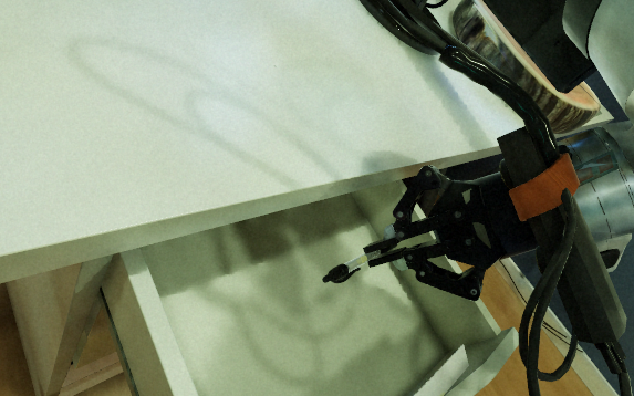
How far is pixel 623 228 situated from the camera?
0.265 metres

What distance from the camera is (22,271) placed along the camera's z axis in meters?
0.199

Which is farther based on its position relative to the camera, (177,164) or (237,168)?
(237,168)

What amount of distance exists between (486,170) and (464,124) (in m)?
1.186

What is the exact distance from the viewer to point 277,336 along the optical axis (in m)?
0.370

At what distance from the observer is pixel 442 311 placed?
0.459m

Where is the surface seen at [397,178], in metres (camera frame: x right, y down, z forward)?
(0.087, -0.022, 0.404)

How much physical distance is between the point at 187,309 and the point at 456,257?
241mm

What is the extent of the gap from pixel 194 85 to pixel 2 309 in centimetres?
75.1

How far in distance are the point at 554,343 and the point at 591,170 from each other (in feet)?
5.466

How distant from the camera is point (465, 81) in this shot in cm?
60.2

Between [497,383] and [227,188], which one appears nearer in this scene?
[227,188]

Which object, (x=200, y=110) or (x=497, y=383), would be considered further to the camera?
(x=497, y=383)

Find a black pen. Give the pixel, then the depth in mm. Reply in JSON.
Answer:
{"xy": [343, 275], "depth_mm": 345}

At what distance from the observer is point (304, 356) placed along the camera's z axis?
0.373 m

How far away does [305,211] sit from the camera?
0.469m

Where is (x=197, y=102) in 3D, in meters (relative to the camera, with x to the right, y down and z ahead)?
(-0.086, -0.070, 0.281)

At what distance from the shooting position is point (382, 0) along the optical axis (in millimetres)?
204
